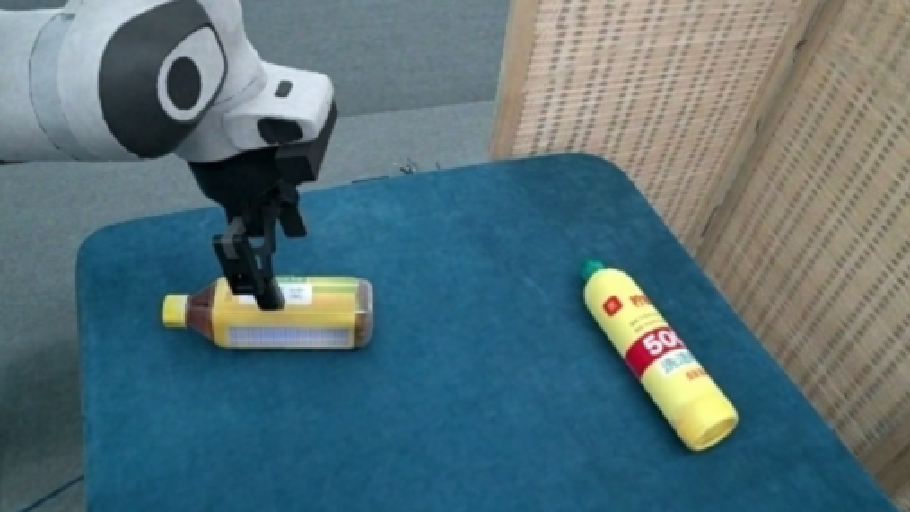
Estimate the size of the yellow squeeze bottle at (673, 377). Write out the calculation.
True size ~ 20.8 cm
Edges: (595, 273), (720, 440)
Size in pixels = sqrt((720 - 595)**2 + (440 - 273)**2) = 209 px
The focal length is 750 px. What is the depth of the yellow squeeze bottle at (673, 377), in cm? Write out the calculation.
Distance = focal length * true size / size in pixels = 750 * 20.8 / 209 = 74.6 cm
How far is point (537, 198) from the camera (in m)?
1.001
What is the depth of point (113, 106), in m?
0.424
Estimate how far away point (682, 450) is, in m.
0.742
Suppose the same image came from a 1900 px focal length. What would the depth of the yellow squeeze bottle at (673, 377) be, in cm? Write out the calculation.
Distance = focal length * true size / size in pixels = 1900 * 20.8 / 209 = 189.1 cm
